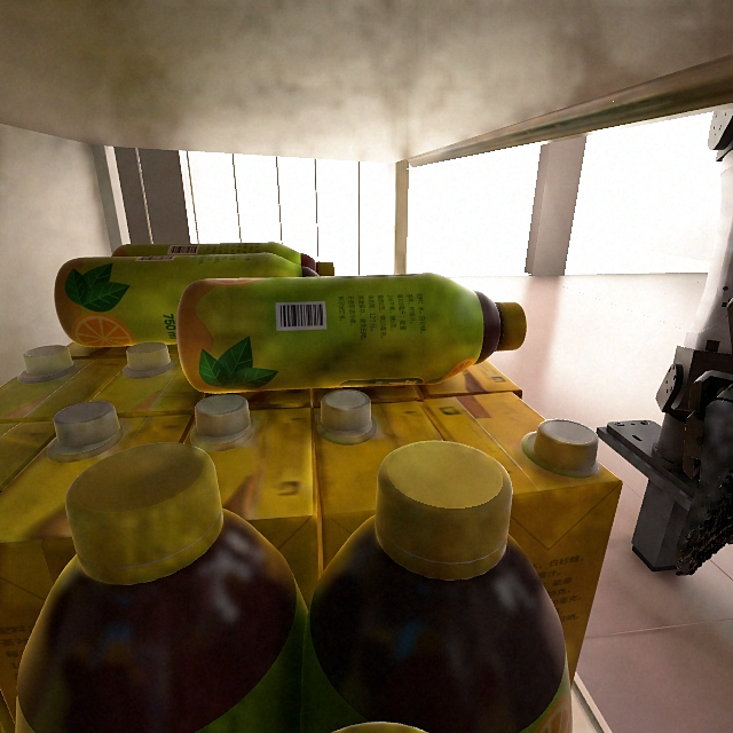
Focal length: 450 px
Does point [478, 33] lie farther from the camera than point [24, 420]? (Y/N)
Answer: N
How far is point [614, 329] from me, looking through this camera (centimetres)?
Answer: 156.2 cm
Distance of point [707, 388] from camera < 11 cm? (Y/N)
Answer: N
Which of the two, point [497, 575] or point [184, 353], is further from the camera?
Answer: point [184, 353]
